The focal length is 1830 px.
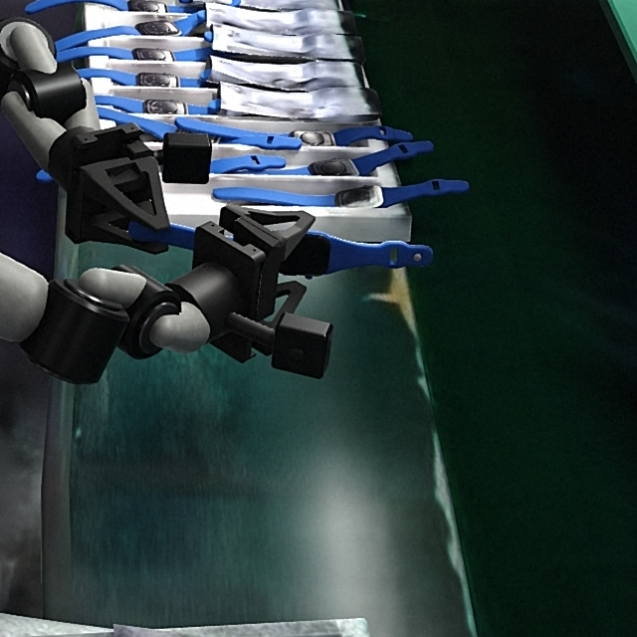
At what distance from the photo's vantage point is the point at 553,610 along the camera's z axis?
55.03 inches

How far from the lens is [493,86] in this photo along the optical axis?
2085 mm

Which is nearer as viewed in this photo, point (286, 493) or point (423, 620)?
point (423, 620)

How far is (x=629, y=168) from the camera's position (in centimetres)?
196.4

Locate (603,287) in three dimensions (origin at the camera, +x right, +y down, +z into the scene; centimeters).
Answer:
(27.7, -3.0, 177.1)

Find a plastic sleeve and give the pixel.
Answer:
[242,74]

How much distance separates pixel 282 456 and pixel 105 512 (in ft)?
0.53

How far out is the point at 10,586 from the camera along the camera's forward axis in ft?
7.86

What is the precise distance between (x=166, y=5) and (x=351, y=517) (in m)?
0.86

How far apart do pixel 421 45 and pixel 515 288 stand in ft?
1.63

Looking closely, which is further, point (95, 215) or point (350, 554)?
point (95, 215)

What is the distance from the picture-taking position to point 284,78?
77.09 inches

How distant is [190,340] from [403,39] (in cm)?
88.1

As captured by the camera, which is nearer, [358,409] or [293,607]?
[293,607]

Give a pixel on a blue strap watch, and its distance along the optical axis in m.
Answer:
(343, 197), 1.805 m

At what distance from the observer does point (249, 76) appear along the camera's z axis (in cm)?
195.0

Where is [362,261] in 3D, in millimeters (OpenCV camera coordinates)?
(37, -47, 1515)

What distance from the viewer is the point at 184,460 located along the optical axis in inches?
58.73

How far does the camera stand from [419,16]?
2.21 m
